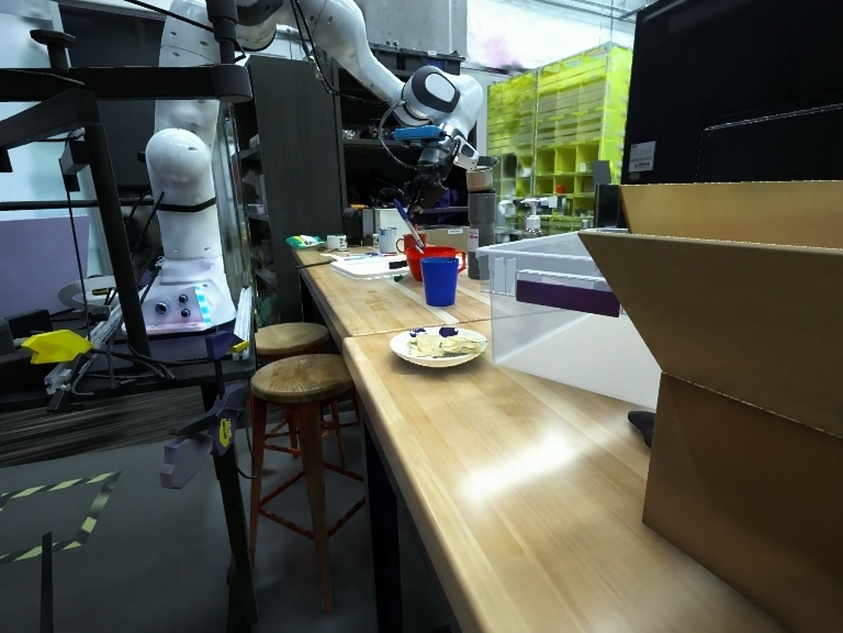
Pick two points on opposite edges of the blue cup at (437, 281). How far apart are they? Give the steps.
Actual span ≈ 7.2 cm
Opposite edges: (422, 281), (457, 281)
Span in pixels = 457 - 422 = 35 px
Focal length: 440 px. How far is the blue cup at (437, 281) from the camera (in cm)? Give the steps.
Distance = focal length × actual span / span in pixels = 440 × 7.2 / 35 = 90.5 cm
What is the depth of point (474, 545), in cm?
29.6
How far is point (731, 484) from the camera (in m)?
0.250
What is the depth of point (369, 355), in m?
0.654
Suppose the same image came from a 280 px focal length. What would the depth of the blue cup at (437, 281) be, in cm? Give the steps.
Distance = focal length × actual span / span in pixels = 280 × 7.2 / 35 = 57.6 cm
